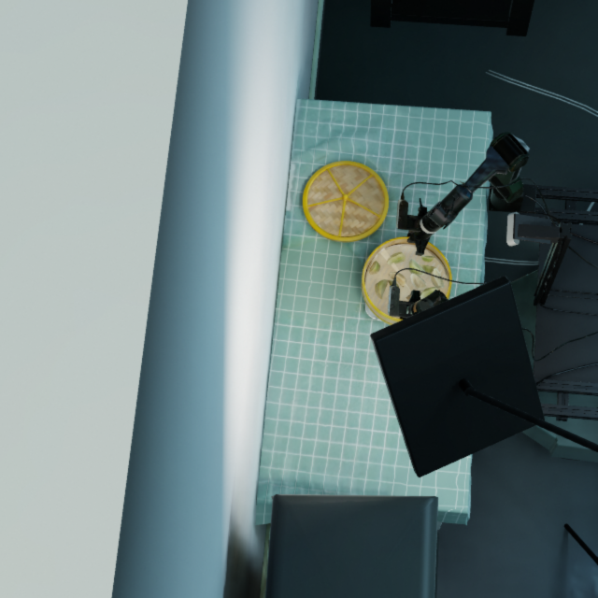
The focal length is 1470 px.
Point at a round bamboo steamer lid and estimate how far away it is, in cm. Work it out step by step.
Pixel: (343, 197)
Edges: (302, 201), (388, 201)
Apparent size = 388 − 302 = 86 px
Actual size ≈ 25.8 cm
Distance from the camera = focal length × actual size / apparent size = 1470 × 25.8 / 86 = 441.0 cm
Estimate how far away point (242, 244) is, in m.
3.328
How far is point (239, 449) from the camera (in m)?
3.628
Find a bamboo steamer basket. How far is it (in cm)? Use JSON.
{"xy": [396, 242], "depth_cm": 430.3}
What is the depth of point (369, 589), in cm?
339.0
